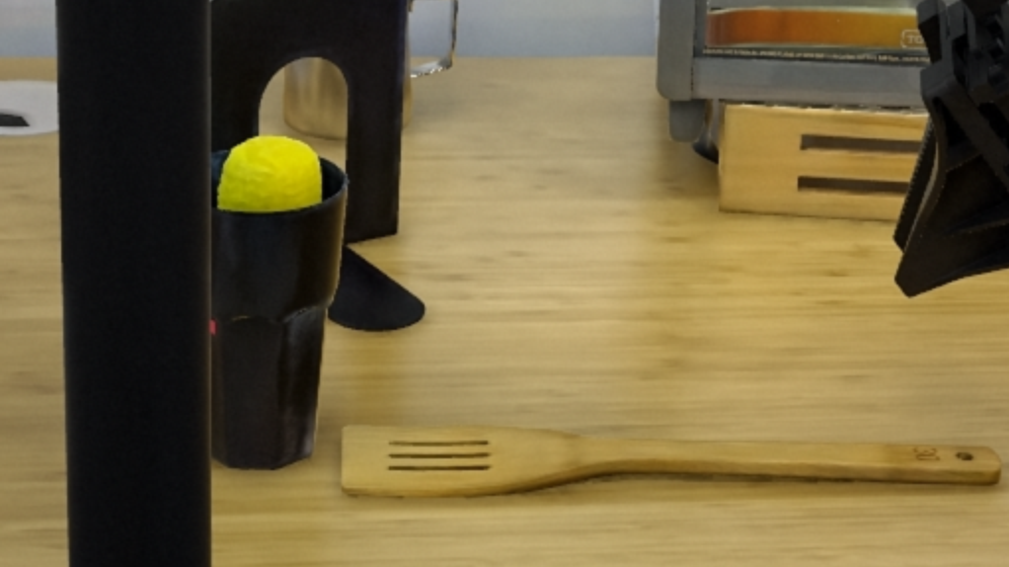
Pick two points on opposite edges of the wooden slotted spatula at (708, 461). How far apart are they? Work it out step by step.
True span ≈ 29.9 cm
Opposite edges: (342, 461), (1001, 461)
Apparent span = 1001 − 342 = 659 px
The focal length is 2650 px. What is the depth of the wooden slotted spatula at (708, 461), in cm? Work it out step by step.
Depth = focal length × true span ÷ apparent span = 2650 × 29.9 ÷ 659 = 120.2 cm
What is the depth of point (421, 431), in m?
1.216
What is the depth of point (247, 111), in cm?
135.8
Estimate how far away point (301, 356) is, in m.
1.170
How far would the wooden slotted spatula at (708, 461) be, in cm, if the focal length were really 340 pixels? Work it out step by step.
Depth = focal length × true span ÷ apparent span = 340 × 29.9 ÷ 659 = 15.4 cm
